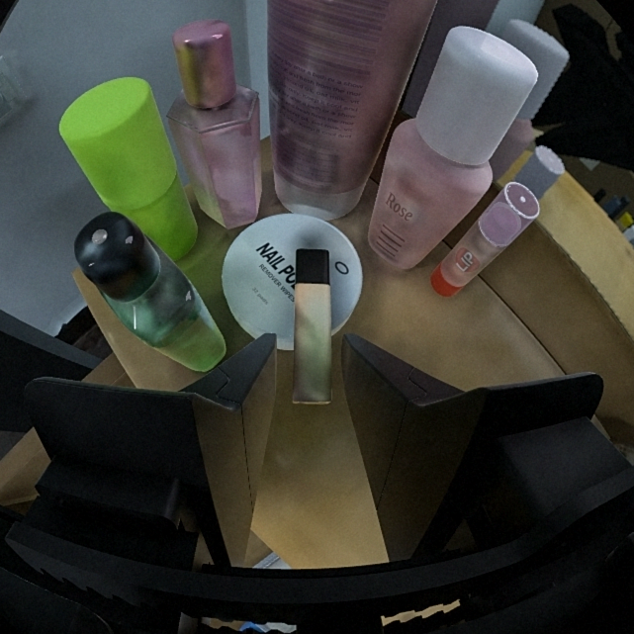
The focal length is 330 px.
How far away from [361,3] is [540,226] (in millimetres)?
110

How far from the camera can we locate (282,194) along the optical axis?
162 mm

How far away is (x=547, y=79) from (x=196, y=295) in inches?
5.24

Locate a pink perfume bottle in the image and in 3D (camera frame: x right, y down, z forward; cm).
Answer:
(234, 127), at (-2.8, -6.7, 10.2)

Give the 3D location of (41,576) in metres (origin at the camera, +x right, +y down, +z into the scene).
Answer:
(-0.039, 0.039, 0.026)

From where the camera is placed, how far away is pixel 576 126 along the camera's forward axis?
77 mm

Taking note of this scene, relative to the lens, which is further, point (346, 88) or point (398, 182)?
point (398, 182)

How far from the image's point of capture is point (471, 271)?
0.14 meters

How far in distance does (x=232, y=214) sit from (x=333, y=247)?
52mm

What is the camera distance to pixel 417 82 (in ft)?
0.37

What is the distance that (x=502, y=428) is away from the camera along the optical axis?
42mm

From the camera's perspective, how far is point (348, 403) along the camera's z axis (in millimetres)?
100

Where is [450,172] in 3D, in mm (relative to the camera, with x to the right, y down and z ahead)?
(44, -46, 97)

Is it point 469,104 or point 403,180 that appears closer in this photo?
point 469,104

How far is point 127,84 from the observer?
8.1 cm

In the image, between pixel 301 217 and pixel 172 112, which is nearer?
pixel 172 112

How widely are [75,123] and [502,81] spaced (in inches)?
4.94

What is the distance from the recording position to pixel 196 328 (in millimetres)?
92
